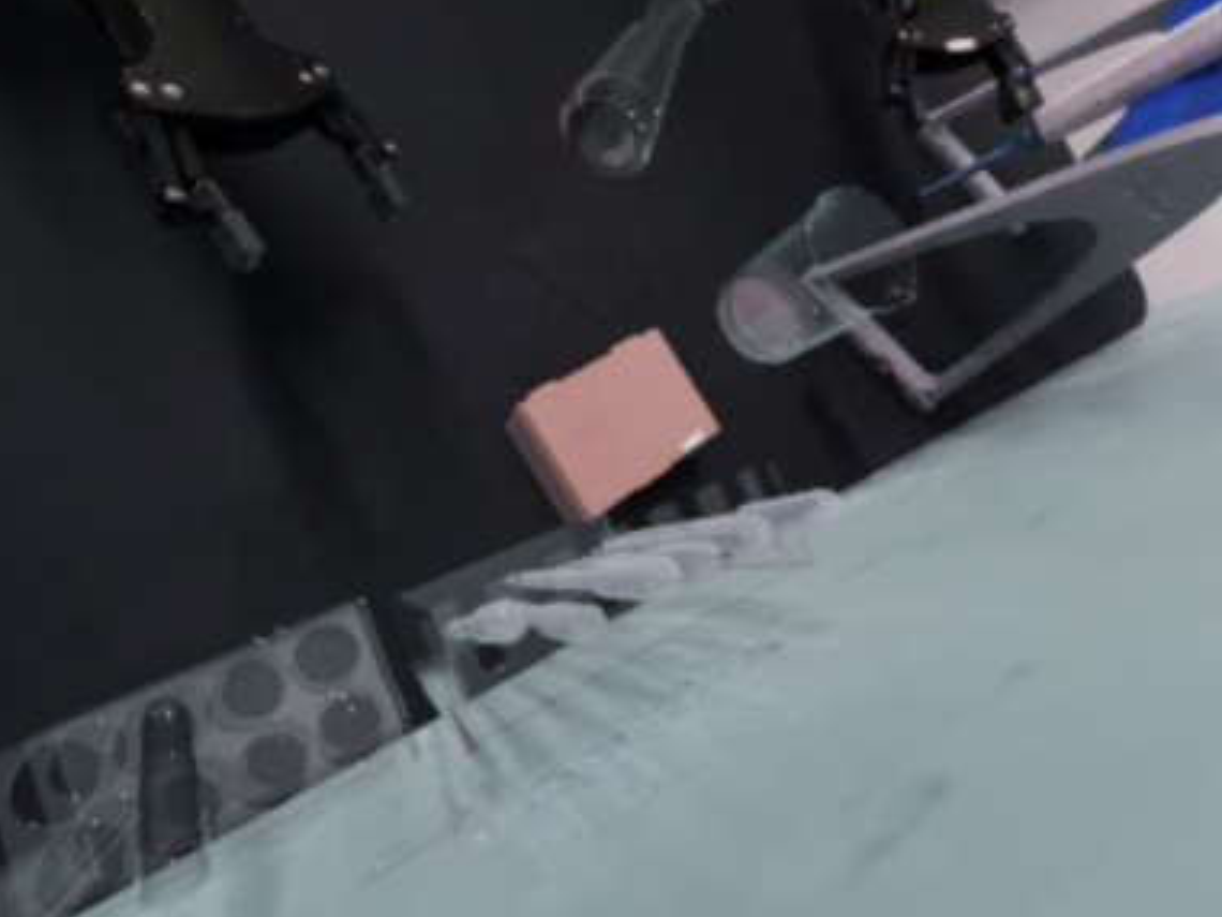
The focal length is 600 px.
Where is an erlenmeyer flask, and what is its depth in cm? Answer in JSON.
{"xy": [638, 82], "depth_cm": 42.1}
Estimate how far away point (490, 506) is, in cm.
39.8
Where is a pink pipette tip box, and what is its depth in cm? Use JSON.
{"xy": [631, 419], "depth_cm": 38.7}
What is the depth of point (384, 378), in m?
0.394
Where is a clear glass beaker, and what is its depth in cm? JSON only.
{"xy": [824, 291], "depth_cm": 39.5}
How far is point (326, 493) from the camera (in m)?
0.366
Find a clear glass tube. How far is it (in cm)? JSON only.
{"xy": [168, 731], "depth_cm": 24.4}
